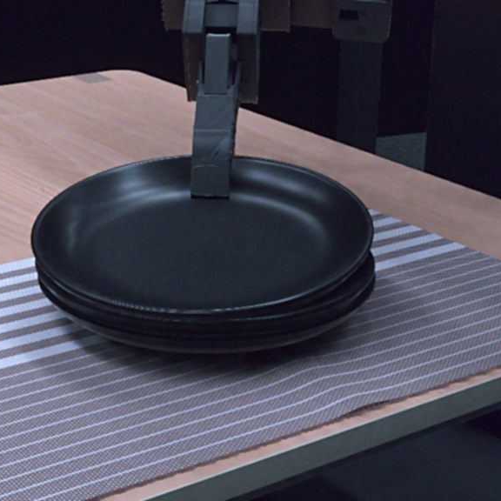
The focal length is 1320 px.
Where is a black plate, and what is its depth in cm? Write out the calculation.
Location: (151, 238)
Opposite edges: (30, 237), (374, 237)
Size in the image = 374 - 30 = 344 px
True size ~ 20.9 cm
Depth = focal length * true size / size in the image = 1320 * 20.9 / 344 = 80.2 cm
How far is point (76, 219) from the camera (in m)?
0.845
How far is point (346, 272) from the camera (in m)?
0.753
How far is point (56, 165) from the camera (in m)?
1.139
